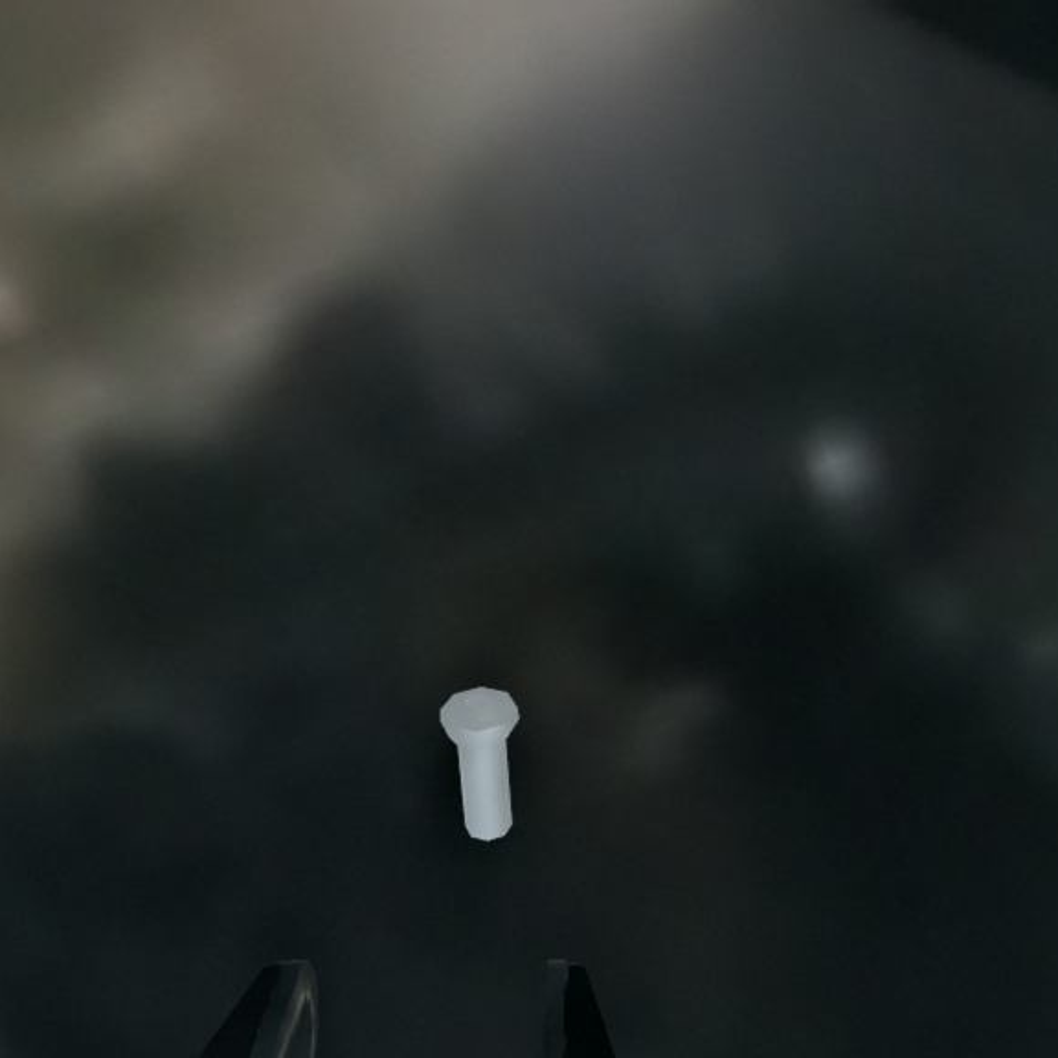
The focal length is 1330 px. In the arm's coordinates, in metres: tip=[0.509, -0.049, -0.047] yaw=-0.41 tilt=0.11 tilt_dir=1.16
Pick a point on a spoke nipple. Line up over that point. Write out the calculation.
Spoke nipple: at (483, 715)
Going straight down, the gripper lands at: (465, 779)
Offset right in the picture ≈ 0.002 m
Offset up in the picture ≈ 0.008 m
Picture right, in the arm's axes = (cos(yaw), sin(yaw)) = (cos(-0.41), sin(-0.41)) = (0.917, -0.399)
Picture up, in the arm's axes = (-sin(yaw), cos(yaw)) = (0.399, 0.917)
Move = offset right × picture right + offset up × picture up = 0.002 × (0.917, -0.399) + 0.008 × (0.399, 0.917) = (0.005, 0.007) m
Target = tip + move = (0.509, -0.049) + (0.005, 0.007) = (0.514, -0.042) m
Length of the move = √(0.005² + 0.007²) = 0.009 m
Lined up before moving (within 0.02 m)? 0.009 < 0.02, so yes
